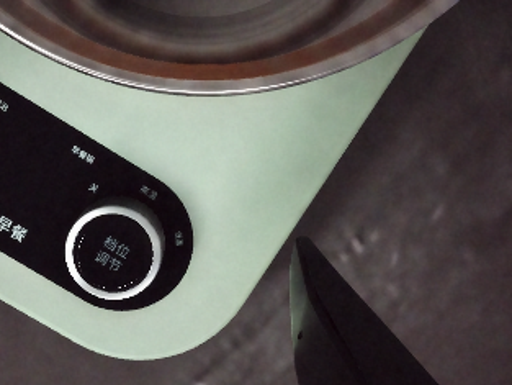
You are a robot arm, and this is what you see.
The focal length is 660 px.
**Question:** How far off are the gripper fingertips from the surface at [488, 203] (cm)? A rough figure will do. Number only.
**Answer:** 22

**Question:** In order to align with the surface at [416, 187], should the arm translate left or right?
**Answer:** right

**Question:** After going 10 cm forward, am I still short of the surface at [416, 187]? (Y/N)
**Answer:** Y

